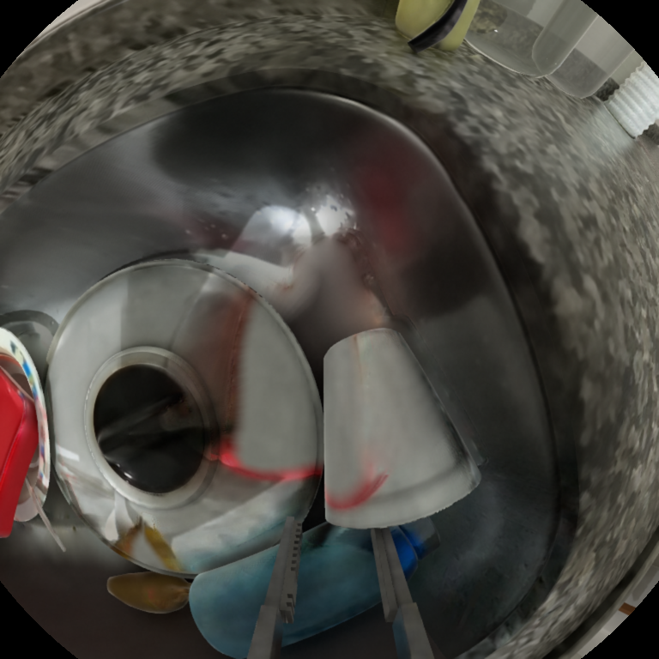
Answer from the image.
Tell me by how much the point at (277,278) is farther from the camera than the white plastic cup at (394,469). Report lengths in cm. Format: JSON
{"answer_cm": 9.3}
checking depth order, the point at (353,601) or the point at (412,583) nearer the camera? Format: JSON
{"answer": "point at (353,601)"}
Estimate, in the real 3D scene, the distance from the point at (289,335) to the white plastic cup at (394,469). Report lengths in cm. Format: JSON
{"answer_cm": 9.7}
